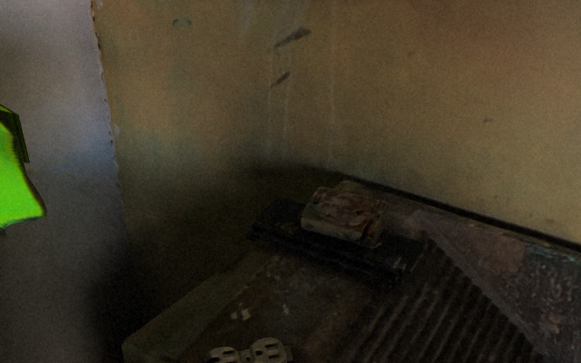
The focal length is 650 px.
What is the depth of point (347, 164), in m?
0.834
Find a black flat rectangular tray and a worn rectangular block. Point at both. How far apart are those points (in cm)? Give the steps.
Black flat rectangular tray: pixel (390, 247), depth: about 69.8 cm
Worn rectangular block: pixel (320, 216), depth: about 70.9 cm
Gap in the image plane: about 8.1 cm
Depth gap = 70.9 - 69.8 = 1.1 cm
Straight-line distance = sqrt(gap in the image plane^2 + depth gap^2) = sqrt(8.1^2 + 1.1^2) = 8.2 cm
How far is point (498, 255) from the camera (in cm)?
74.2
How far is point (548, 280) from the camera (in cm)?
72.3
